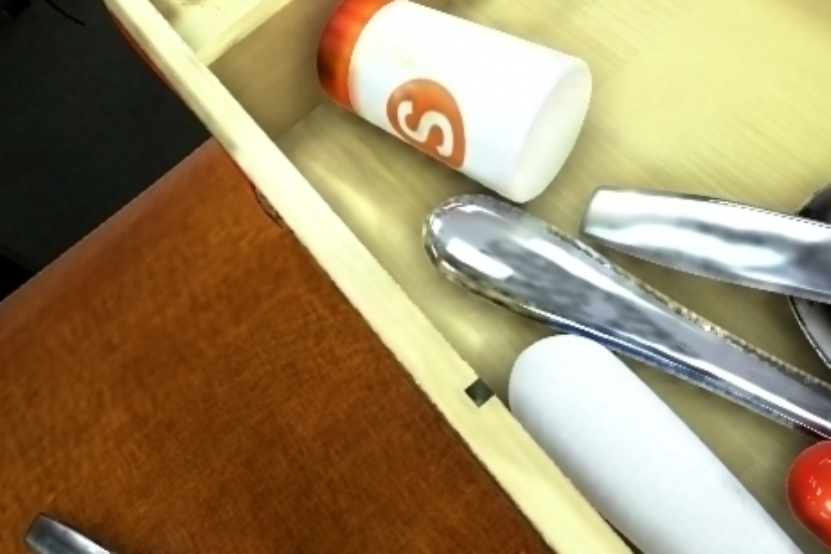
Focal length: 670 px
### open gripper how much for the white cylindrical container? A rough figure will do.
The true width of the white cylindrical container is 3 centimeters.

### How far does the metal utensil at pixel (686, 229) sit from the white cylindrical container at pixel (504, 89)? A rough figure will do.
Straight-line distance, the white cylindrical container at pixel (504, 89) to the metal utensil at pixel (686, 229): 5 centimeters.

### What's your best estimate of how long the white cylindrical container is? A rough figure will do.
The physical length of the white cylindrical container comes to roughly 6 centimeters.

